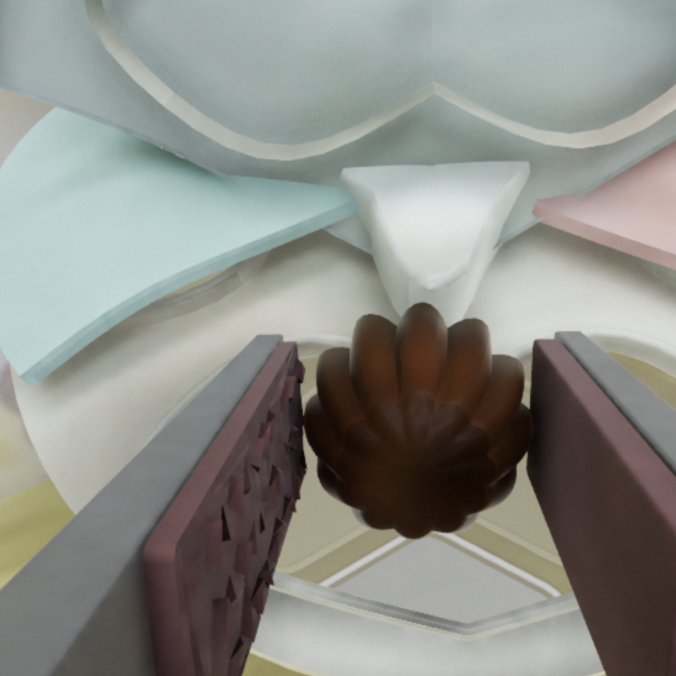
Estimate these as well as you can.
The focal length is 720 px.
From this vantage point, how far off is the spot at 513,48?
9.4cm.
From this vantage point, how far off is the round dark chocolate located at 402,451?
7.6cm.
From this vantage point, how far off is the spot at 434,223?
9.6cm.
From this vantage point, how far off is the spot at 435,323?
8.7cm.
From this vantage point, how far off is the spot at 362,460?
7.8cm.
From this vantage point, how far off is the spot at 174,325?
10.9cm.
